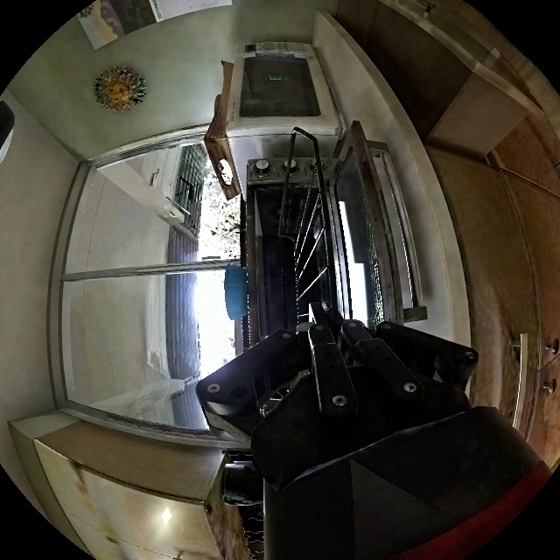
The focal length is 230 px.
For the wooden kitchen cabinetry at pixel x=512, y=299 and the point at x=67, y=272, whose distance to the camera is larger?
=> the point at x=67, y=272
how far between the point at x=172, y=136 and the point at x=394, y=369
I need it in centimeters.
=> 151.1 centimeters
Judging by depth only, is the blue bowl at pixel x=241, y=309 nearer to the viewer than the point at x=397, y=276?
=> no
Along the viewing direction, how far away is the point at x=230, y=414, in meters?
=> 0.072 meters
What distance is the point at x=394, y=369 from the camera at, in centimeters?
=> 7.5 centimeters
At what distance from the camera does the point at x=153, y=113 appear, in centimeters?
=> 87.8 centimeters
